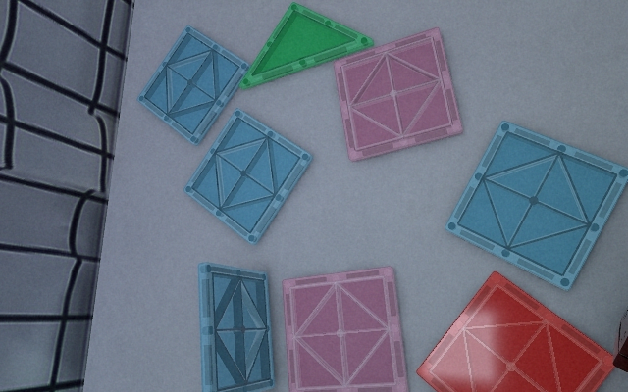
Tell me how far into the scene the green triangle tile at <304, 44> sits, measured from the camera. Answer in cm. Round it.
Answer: 38 cm
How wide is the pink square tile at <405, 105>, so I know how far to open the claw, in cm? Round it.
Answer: 7 cm
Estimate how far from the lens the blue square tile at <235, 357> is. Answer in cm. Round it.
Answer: 30 cm
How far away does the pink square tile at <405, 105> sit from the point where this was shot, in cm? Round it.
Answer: 34 cm
